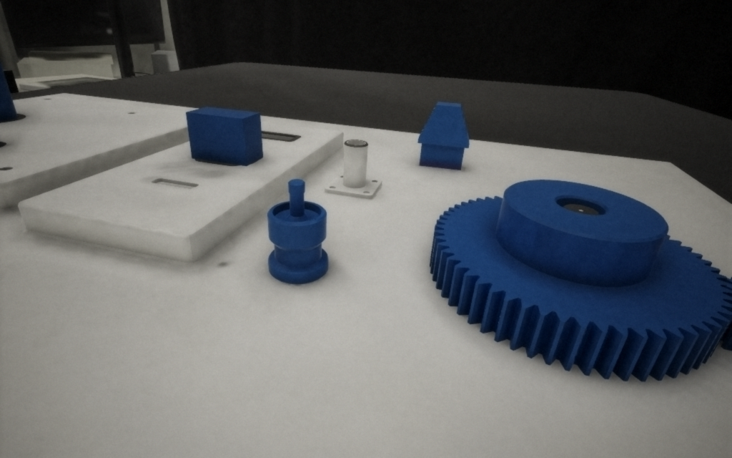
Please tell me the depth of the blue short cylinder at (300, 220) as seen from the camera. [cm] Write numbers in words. nine centimetres
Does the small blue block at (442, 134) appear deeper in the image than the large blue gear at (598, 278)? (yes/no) yes
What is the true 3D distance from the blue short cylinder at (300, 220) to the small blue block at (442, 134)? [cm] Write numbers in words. ten centimetres
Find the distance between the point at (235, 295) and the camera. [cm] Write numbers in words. nine centimetres
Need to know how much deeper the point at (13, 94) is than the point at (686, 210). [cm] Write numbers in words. sixteen centimetres
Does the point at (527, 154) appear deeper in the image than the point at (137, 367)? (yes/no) yes
